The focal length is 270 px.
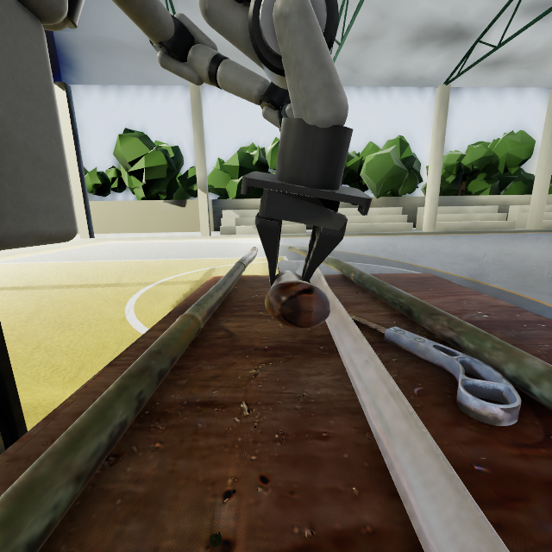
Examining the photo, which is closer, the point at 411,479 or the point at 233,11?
the point at 411,479

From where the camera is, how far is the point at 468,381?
198mm

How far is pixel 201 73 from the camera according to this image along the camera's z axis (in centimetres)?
62.8

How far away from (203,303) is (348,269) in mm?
325

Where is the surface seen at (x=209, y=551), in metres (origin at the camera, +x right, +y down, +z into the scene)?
(-0.027, 0.111, 0.110)

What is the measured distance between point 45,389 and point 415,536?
5.877 feet

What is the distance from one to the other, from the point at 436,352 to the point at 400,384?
53 millimetres

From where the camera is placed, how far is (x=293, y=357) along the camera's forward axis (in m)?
0.260

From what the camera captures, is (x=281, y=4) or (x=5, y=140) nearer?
(x=281, y=4)

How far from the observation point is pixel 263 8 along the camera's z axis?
167 millimetres

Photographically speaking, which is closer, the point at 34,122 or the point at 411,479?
the point at 411,479

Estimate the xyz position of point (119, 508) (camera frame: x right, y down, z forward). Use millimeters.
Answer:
(-73, 108, 127)

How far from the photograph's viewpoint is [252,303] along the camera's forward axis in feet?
1.397

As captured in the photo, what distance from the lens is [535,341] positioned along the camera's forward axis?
0.284 m

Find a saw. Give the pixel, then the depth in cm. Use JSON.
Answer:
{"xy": [492, 412], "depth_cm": 17.1}

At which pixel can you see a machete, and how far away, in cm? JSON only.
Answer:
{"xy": [284, 293], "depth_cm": 16.9}

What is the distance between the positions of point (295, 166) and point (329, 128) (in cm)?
3.5

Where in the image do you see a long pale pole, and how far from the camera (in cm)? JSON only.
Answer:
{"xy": [435, 498], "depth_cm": 10.2}

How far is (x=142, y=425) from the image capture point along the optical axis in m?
0.177

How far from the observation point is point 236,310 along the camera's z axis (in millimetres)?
392

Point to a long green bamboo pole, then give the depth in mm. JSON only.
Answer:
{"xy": [465, 337], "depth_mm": 245}
